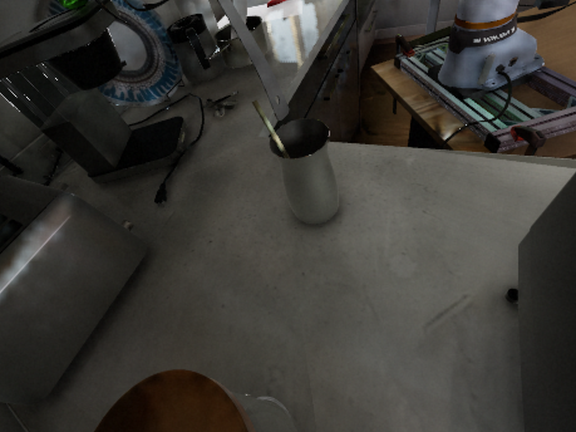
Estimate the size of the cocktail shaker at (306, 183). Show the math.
Actual size: about 16.9 cm
Opposite edges: (296, 119), (313, 223)
Apparent size = sqrt((313 - 296)^2 + (223 - 119)^2) = 105 px
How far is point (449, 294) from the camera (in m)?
0.336
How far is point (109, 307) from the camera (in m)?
0.478
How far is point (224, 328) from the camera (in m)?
0.394
